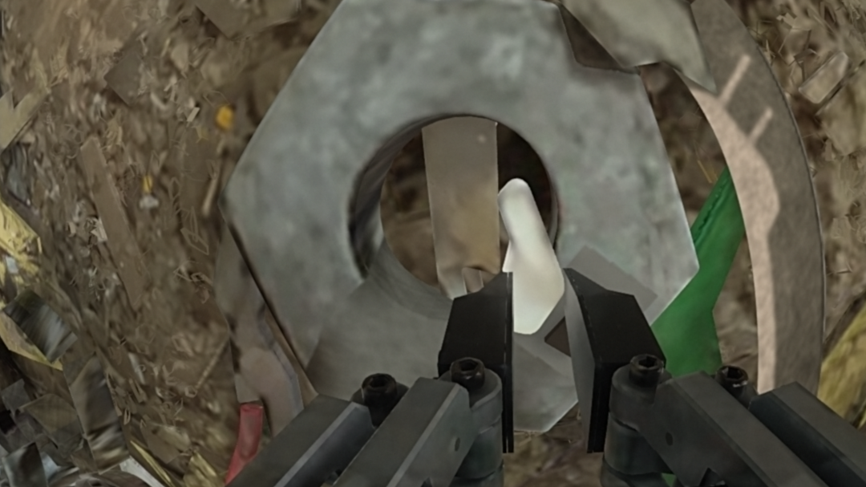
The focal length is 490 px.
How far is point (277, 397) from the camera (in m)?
0.219
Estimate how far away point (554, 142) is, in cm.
15.5
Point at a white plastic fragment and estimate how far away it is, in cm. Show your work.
Position in the image: (512, 201)
Opposite edges: (515, 178), (542, 323)
Size in pixels = √((542 − 515)² + (323 − 178)²) = 147 px
Physical size ≈ 3.9 cm
Depth = focal length × physical size ÷ size in pixels = 490 × 3.9 ÷ 147 = 13.0 cm
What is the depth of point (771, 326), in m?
0.191
